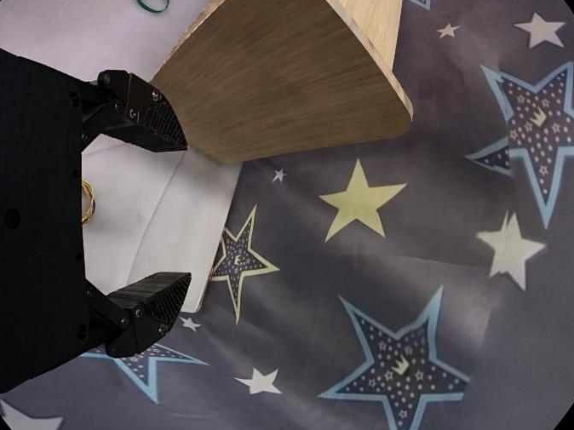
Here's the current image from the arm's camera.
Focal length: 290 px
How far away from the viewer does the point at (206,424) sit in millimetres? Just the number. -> 192
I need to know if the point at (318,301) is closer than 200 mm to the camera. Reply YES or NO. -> NO
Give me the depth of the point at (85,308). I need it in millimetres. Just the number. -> 68
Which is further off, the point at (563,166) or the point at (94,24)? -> point at (94,24)
